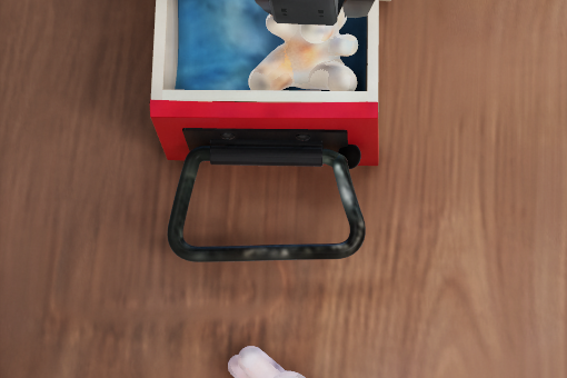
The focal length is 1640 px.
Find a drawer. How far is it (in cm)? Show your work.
Pixel: (351, 123)
Opposite edges: (151, 98), (377, 98)
Size in pixels = 377 - 151 = 226 px
Physical size ≈ 11.4 cm
Depth = focal length * physical size / size in pixels = 1640 * 11.4 / 226 = 82.7 cm
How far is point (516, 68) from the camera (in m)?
0.924
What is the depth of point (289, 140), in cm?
85.7
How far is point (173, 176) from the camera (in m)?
0.904
